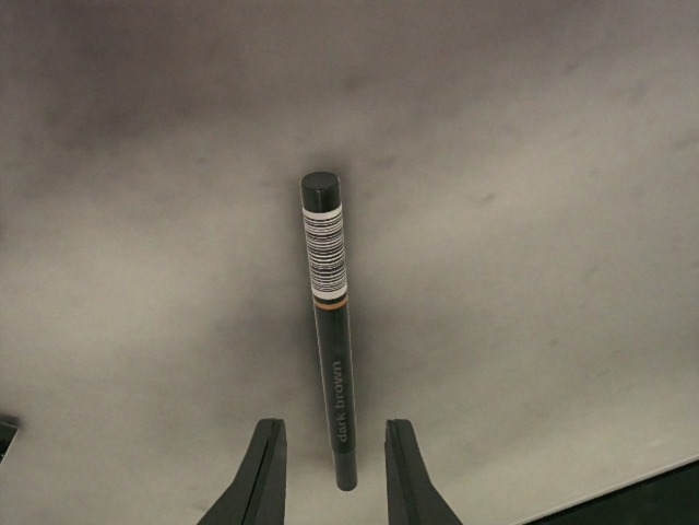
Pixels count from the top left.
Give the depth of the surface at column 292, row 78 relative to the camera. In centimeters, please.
It's about 13.5 centimeters away.

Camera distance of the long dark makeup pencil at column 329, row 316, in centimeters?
It's about 16.8 centimeters away.

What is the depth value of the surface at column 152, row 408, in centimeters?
Its depth is about 20.7 centimeters.

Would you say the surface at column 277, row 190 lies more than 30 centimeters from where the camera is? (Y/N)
N

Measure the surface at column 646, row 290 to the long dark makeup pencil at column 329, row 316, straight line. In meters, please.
Straight line: 0.105 meters.

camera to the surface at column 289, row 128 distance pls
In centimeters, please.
About 14.3 centimeters from the camera.

